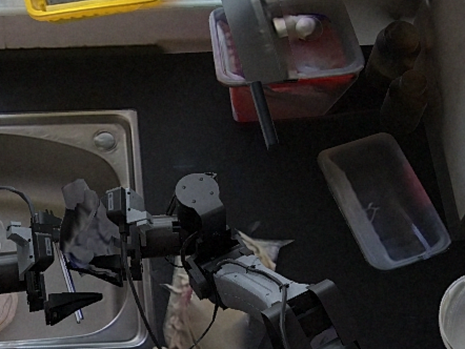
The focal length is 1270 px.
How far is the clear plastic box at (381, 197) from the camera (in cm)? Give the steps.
Actual span ≈ 21.4 cm
Opposite edges: (352, 141), (415, 262)
Span in the image = √((415 - 352)² + (262 - 141)²) = 136 px
Distance = focal length × actual span / span in the image = 1270 × 21.4 / 136 = 199.8 cm
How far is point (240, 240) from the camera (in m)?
1.69
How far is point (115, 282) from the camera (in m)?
1.73
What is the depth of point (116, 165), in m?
2.03
